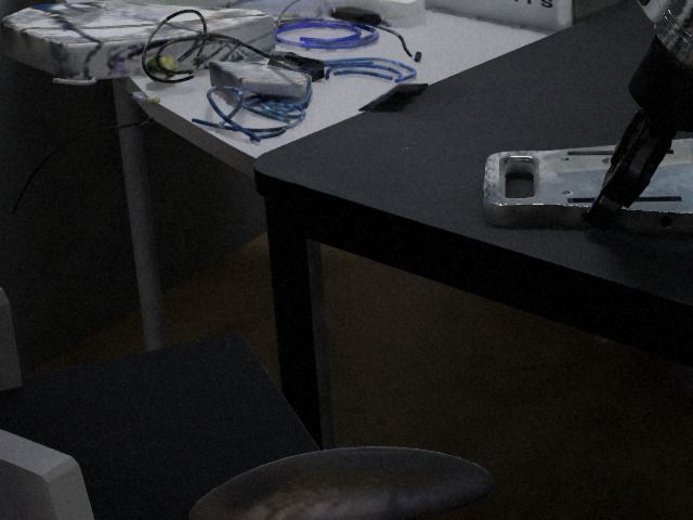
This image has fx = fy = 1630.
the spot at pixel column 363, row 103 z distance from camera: 179 cm
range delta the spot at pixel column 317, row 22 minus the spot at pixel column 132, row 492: 79 cm
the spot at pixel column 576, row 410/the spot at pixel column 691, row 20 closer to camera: the spot at pixel column 691, row 20
